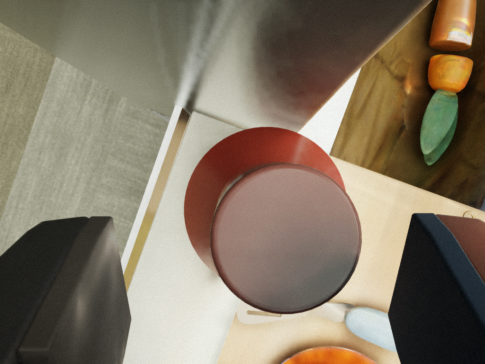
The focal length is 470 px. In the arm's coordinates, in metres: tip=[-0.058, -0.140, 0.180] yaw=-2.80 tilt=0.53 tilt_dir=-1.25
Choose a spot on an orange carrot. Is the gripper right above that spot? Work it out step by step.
Orange carrot: at (434, 141)
Spot straight below the gripper: (248, 213)
Error right in the image ≈ 0.167 m
Error up in the image ≈ 0.036 m
Image right, in the arm's axes = (cos(yaw), sin(yaw)) = (cos(-2.80), sin(-2.80)) = (-0.942, -0.335)
Image up, in the arm's axes = (-sin(yaw), cos(yaw)) = (0.335, -0.942)
Move = error right × image right + error up × image up = 0.167 × (-0.942, -0.335) + 0.036 × (0.335, -0.942) = (-0.145, -0.090) m
New position = tip + move = (-0.058, -0.140) + (-0.145, -0.090) = (-0.203, -0.230) m
Distance to move = √((-0.145)² + (-0.090)²) = 0.171 m
Lined up (within 0.02 m)? 0.171 ≥ 0.02, so no
